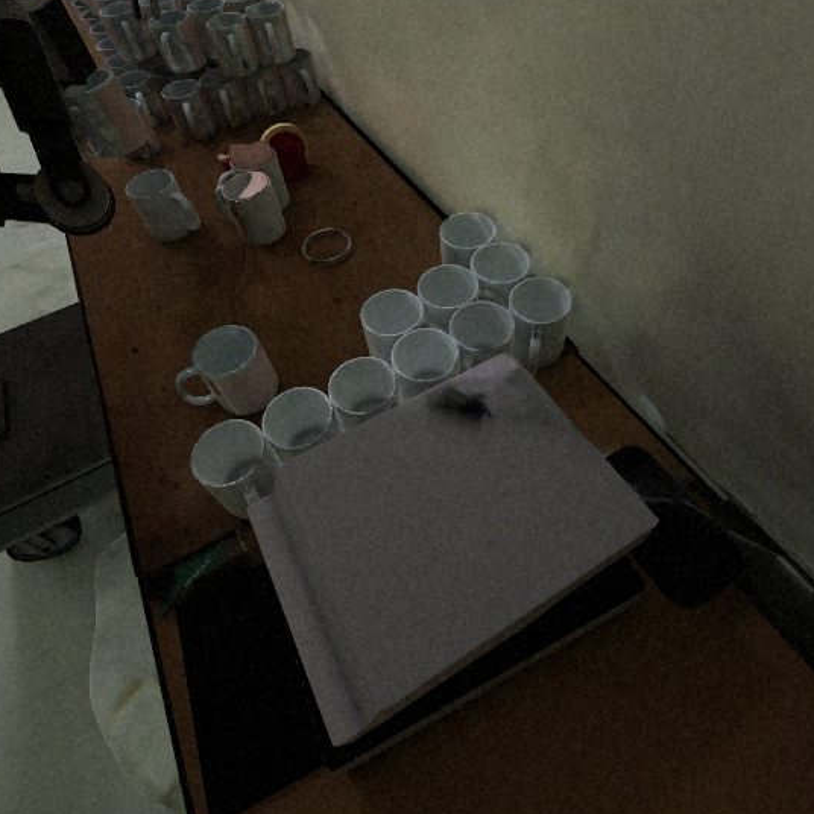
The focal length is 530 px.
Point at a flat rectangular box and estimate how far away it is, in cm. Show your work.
Pixel: (391, 577)
Opposite edges: (316, 603), (576, 425)
Size in pixels = sqrt((576 - 316)**2 + (603 - 425)**2) = 315 px
Actual size ~ 28.1 cm
Depth = focal length * actual size / size in pixels = 530 * 28.1 / 315 = 47.3 cm
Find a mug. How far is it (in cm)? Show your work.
Pixel: (189, 49)
Opposite edges: (159, 49), (195, 34)
Size in pixels = sqrt((195 - 159)**2 + (49 - 34)**2) = 39 px
Actual size ~ 8.4 cm
Depth = focal length * actual size / size in pixels = 530 * 8.4 / 39 = 114.2 cm
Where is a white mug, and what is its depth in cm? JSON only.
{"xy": [157, 202], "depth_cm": 91.0}
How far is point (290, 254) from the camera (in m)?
0.925
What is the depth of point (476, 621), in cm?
40.7
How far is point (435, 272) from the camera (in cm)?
74.0
